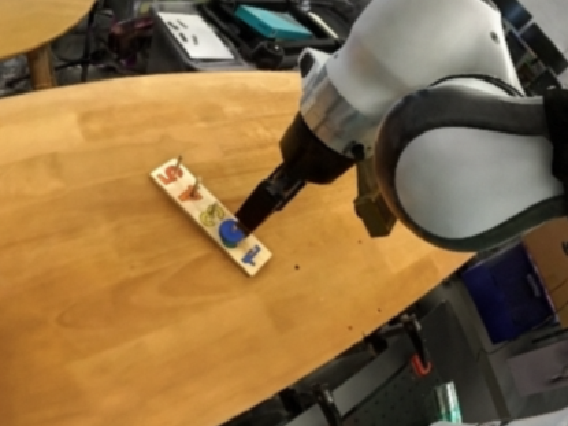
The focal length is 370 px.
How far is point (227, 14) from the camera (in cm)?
120.8
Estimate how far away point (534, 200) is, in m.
0.14
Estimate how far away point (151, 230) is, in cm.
50.5
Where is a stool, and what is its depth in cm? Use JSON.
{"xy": [37, 23], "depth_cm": 53.2}
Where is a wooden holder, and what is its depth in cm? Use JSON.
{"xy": [195, 192], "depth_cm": 53.1}
